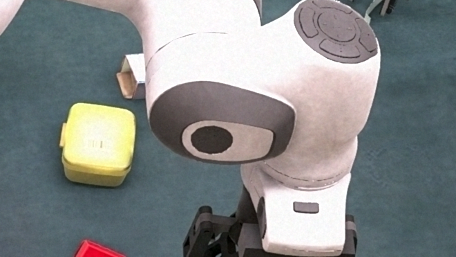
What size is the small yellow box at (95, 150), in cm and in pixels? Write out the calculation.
True span ≈ 9.4 cm
Edge pixels: (91, 184), (102, 106)
Span in pixels = √((102 − 91)² + (184 − 106)²) = 79 px
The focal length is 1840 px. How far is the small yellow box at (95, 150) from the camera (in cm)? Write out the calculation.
Distance from the camera = focal length × true span ÷ span in pixels = 1840 × 9.4 ÷ 79 = 218.9 cm
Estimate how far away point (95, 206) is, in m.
2.066
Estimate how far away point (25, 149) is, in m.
2.108
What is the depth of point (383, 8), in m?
2.341
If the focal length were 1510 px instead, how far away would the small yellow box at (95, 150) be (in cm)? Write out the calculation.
Distance from the camera = focal length × true span ÷ span in pixels = 1510 × 9.4 ÷ 79 = 179.7 cm
